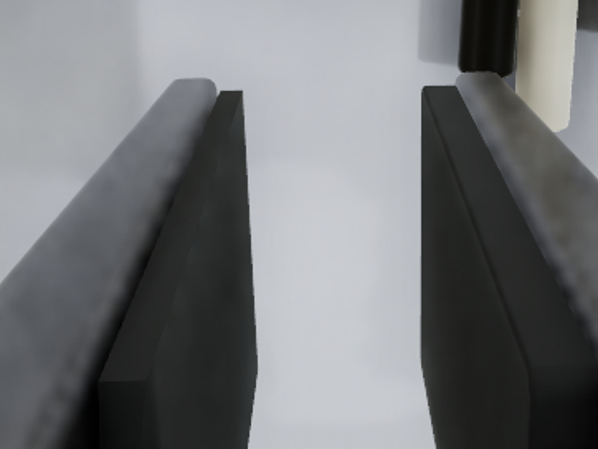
(1) Does the camera see the surface at x=63, y=86 at a greater distance than the surface at x=180, y=426? Answer yes or no.
Solution: Yes
(2) Estimate, in the real 3D scene, the distance from the surface at x=172, y=301 to the surface at x=367, y=397. Answer in millimetres.
Solution: I'd say 102 millimetres.
(3) please estimate depth for the surface at x=146, y=177
Answer in millimetres.
Solution: That's 64 millimetres.
